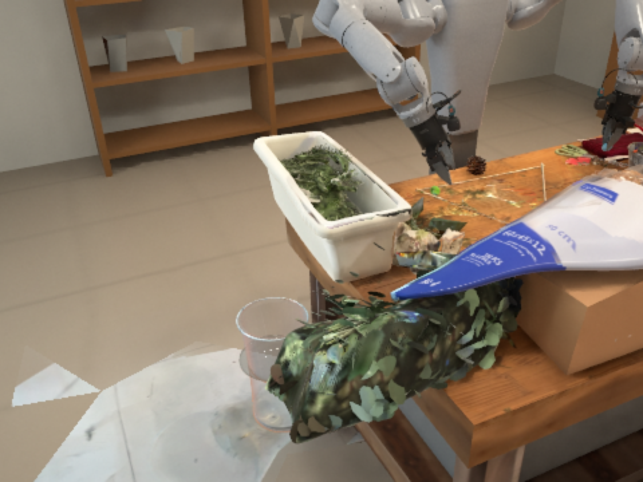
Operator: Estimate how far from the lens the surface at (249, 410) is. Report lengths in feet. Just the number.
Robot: 7.0
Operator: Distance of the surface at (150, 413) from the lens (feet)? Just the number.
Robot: 7.0
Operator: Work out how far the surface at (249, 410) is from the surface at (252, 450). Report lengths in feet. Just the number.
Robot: 0.6
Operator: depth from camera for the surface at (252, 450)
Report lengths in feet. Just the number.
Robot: 6.5
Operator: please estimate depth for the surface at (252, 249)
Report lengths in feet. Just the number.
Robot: 10.0
